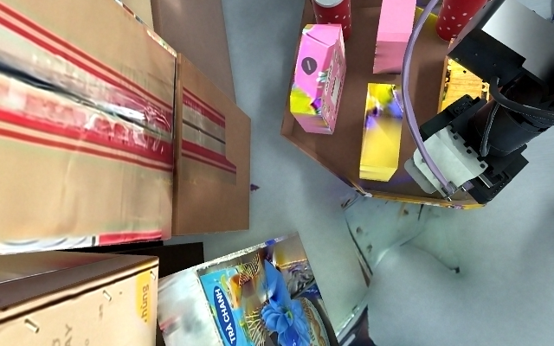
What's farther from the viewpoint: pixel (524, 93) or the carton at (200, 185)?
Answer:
the carton at (200, 185)
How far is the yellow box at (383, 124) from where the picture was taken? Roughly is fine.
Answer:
0.47 m
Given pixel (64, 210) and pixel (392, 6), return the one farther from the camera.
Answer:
pixel (392, 6)
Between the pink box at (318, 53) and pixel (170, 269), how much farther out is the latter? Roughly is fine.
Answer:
0.09 m
